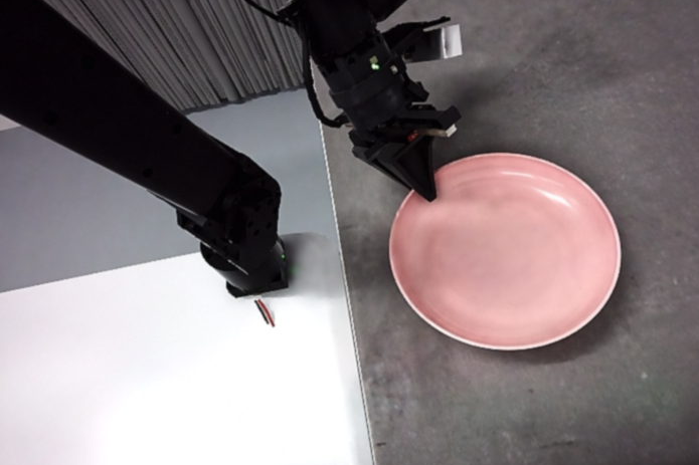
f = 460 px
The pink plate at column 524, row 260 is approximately 0.20 m in width.
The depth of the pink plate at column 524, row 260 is 0.42 m.
